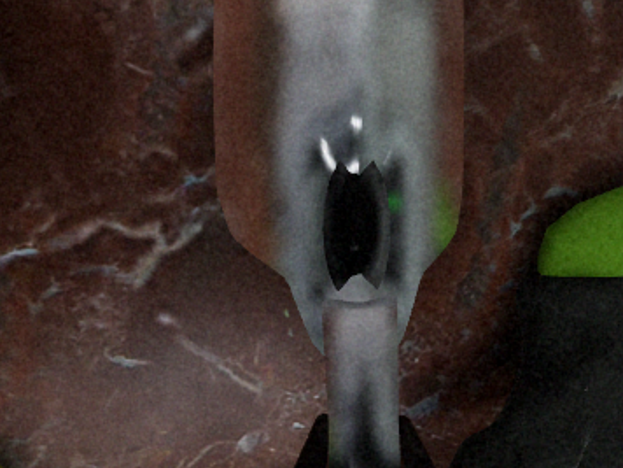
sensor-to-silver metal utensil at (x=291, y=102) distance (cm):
6.6
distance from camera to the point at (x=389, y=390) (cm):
6.5
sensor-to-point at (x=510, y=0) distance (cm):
12.0
